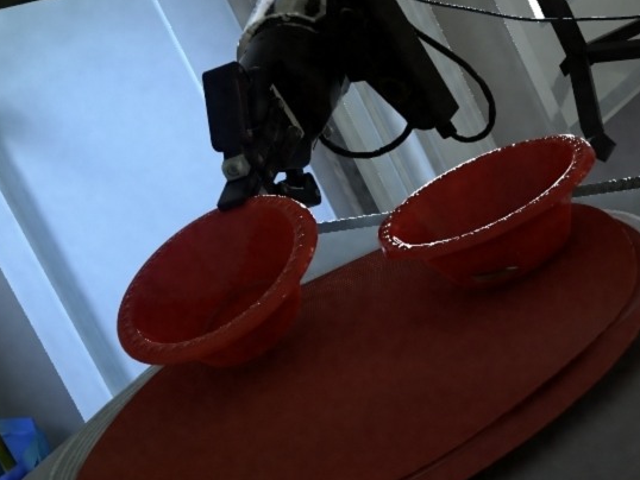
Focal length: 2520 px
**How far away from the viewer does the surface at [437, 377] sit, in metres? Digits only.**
1.49

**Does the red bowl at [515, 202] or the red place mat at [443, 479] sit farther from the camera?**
red bowl

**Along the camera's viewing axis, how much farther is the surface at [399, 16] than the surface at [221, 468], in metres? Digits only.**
0.26

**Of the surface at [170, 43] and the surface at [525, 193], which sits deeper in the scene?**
surface at [170, 43]

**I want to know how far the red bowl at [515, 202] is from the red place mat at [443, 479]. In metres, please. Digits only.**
0.32

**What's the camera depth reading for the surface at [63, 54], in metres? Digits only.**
3.40

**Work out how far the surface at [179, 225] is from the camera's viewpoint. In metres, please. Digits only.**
3.44

